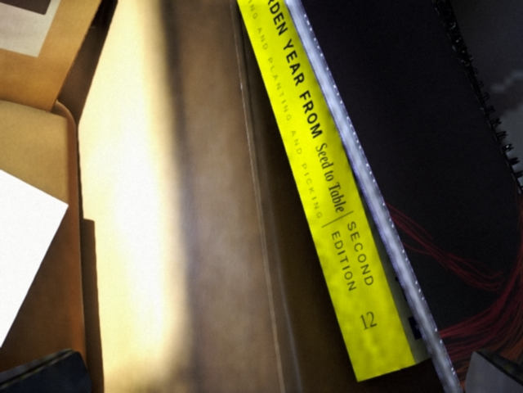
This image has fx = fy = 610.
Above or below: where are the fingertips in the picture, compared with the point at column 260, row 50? below
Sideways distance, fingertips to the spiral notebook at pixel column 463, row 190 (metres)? 0.080 to the right
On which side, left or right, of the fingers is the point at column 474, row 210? right
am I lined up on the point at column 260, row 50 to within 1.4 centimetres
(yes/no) no
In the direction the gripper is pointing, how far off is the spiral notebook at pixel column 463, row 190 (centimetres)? 16.2
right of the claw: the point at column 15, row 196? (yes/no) no
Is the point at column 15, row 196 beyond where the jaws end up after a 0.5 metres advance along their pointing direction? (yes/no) no
